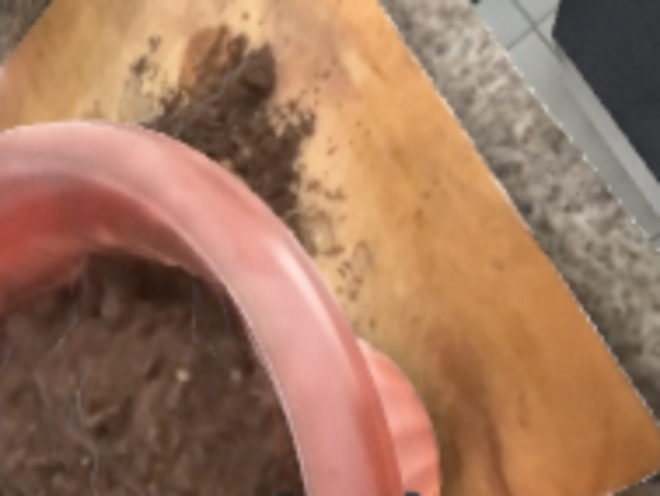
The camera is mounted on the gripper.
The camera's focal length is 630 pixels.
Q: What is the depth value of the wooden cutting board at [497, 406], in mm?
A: about 214 mm
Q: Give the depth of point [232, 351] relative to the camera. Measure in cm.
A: about 11.8 cm
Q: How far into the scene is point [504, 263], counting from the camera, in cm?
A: about 22.1 cm
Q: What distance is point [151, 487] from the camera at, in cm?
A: about 12.6 cm
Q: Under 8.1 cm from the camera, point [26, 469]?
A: no
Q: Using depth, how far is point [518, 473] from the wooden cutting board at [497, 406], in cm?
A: about 2.4 cm
